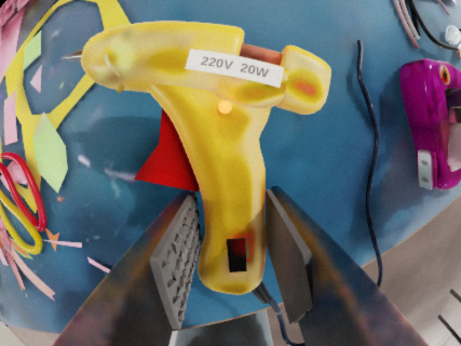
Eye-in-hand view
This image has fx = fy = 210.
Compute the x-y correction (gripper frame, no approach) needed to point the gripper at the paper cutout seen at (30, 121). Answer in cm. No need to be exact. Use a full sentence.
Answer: Aligning the claw with the paper cutout seen at (30, 121) in the tool frame takes 17cm to the left and 6cm up.
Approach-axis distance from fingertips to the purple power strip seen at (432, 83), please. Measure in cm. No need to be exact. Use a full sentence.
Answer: The axial distance from the jaws to the purple power strip seen at (432, 83) is 1cm.
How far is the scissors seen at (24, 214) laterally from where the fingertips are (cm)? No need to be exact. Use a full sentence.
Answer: Relative to the jaws, the side-to-side position of the scissors seen at (24, 214) is 20cm to the left.
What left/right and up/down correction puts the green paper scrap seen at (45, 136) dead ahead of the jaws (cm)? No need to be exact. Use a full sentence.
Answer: The sideways and vertical offset from the gripper's axis to the green paper scrap seen at (45, 136) is 15cm to the left and 5cm up.
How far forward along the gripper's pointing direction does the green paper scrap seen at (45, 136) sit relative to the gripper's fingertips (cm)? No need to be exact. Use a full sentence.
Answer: The approach-axis offset between the TCP and the green paper scrap seen at (45, 136) is 4cm.
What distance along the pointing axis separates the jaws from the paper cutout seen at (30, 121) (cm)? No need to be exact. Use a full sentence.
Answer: Along the tool axis, the paper cutout seen at (30, 121) sits beyond the tool tip by 4cm.
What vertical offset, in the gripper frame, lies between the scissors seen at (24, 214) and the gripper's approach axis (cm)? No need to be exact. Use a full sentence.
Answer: On the wrist cam picture, the scissors seen at (24, 214) are away from where the fingers aim, vertically, by 2cm down.
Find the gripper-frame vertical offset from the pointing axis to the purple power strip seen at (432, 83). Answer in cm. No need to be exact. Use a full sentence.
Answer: The TCP, moving up or down in the gripper's frame to center on the purple power strip seen at (432, 83), needs to go 8cm up.
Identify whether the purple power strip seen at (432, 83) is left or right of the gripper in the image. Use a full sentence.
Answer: The lateral correction needed for the purple power strip seen at (432, 83) is to the right.
